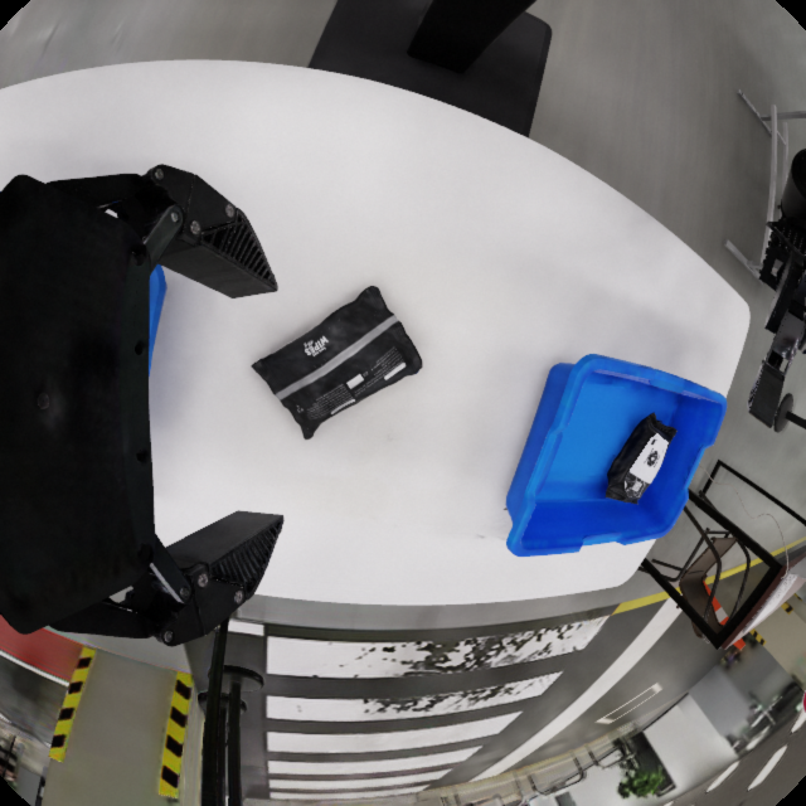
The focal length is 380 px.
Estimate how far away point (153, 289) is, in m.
0.22
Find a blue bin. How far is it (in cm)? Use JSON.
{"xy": [579, 436], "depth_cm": 44.5}
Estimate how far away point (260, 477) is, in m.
0.38
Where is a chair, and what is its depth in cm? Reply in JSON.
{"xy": [714, 552], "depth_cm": 126.0}
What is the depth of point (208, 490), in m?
0.37
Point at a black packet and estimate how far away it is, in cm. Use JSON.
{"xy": [341, 348], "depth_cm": 31.6}
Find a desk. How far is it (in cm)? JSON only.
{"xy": [728, 637], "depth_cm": 66.2}
